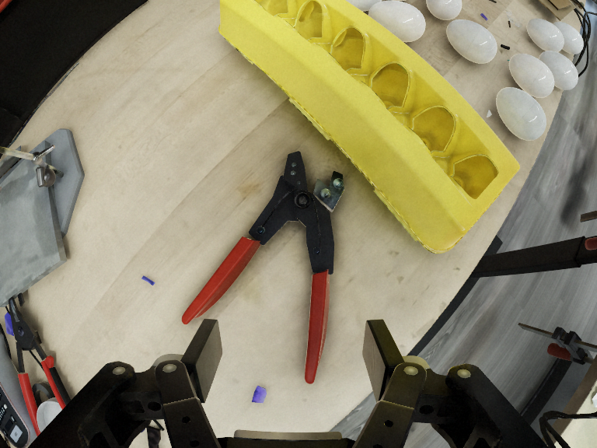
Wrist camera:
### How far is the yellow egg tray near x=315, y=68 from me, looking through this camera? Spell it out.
Eighteen centimetres.

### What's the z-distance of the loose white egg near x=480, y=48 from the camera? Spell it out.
Twenty-three centimetres.

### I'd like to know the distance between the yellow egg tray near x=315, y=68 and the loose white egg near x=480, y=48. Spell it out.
Twenty centimetres.

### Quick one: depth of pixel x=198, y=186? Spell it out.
Twenty-four centimetres.

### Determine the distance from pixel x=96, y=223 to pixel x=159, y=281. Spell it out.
Nine centimetres.

